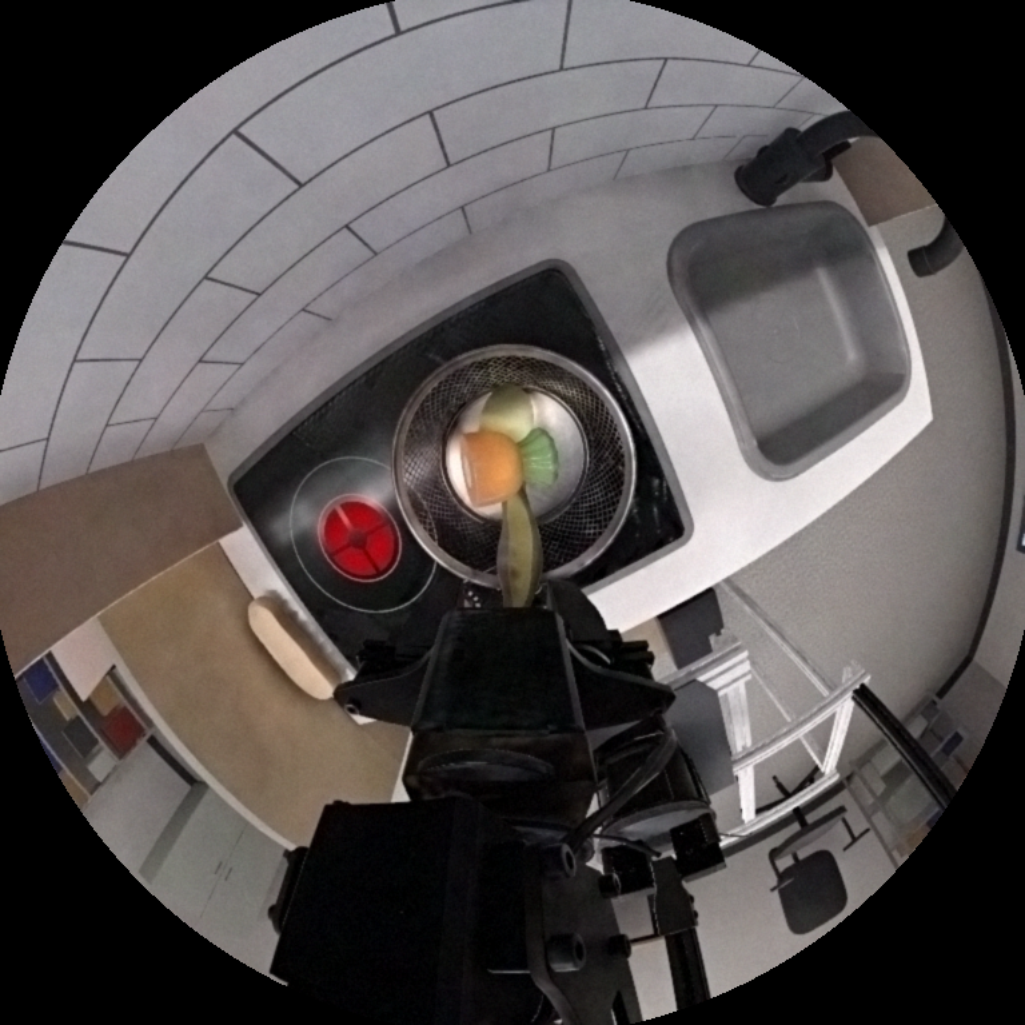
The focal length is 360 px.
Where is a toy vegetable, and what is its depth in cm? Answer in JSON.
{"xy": [502, 457], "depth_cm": 16.2}
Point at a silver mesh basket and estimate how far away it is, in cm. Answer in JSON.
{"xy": [550, 501], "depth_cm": 20.6}
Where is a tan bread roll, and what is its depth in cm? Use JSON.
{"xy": [308, 675], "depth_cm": 23.0}
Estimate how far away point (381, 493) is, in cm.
20.9
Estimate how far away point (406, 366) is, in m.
0.188
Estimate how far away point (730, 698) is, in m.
0.283
